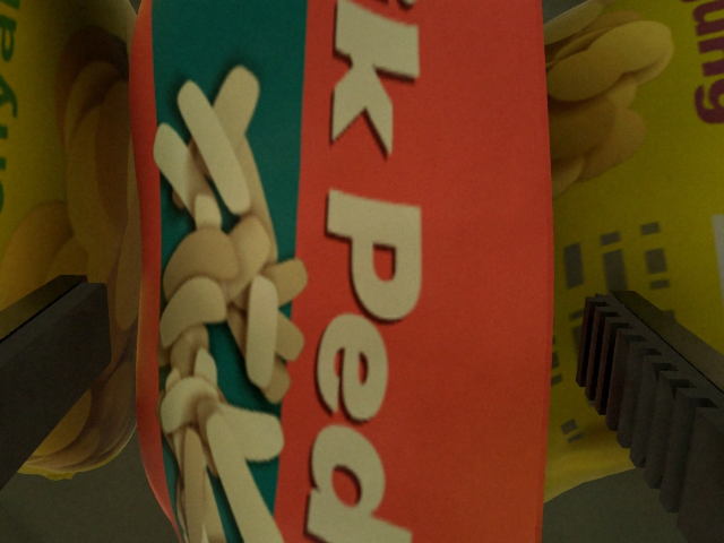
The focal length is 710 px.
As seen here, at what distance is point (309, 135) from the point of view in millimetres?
90

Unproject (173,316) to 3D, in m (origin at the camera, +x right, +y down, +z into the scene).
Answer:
(-0.027, 0.006, 0.100)

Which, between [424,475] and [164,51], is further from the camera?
[164,51]

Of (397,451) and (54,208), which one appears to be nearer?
(397,451)

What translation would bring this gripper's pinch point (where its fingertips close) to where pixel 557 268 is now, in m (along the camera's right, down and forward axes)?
(0.033, -0.008, 0.016)

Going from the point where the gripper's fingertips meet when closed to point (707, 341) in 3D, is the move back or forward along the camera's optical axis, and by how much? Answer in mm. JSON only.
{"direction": "forward", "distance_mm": 24}

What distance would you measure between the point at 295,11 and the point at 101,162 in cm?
5.0

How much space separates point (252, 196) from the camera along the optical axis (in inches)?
3.66

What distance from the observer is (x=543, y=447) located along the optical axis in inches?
2.97

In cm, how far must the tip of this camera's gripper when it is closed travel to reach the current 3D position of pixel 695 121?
6.1

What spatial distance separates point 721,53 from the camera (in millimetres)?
107

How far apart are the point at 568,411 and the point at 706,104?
55mm

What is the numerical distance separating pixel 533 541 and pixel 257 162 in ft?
0.184

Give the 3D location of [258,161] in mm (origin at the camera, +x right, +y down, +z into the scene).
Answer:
(-13, -14, 93)

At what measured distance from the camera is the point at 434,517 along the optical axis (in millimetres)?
75

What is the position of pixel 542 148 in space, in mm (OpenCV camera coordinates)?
(19, -13, 74)

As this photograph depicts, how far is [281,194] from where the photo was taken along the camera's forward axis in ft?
0.301

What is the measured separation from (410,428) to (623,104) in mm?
64

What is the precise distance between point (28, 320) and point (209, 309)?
0.023m

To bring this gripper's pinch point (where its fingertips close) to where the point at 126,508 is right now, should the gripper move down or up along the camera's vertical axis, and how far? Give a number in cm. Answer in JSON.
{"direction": "down", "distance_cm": 5.8}

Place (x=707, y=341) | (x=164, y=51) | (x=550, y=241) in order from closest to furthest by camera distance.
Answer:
(x=550, y=241) → (x=164, y=51) → (x=707, y=341)

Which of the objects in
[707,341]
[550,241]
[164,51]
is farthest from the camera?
[707,341]

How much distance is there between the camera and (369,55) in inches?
3.29

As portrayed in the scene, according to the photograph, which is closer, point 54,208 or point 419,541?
point 419,541

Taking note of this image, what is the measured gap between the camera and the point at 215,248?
9.5cm

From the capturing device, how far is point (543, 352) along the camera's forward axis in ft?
0.245

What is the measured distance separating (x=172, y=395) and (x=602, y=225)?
0.070 metres
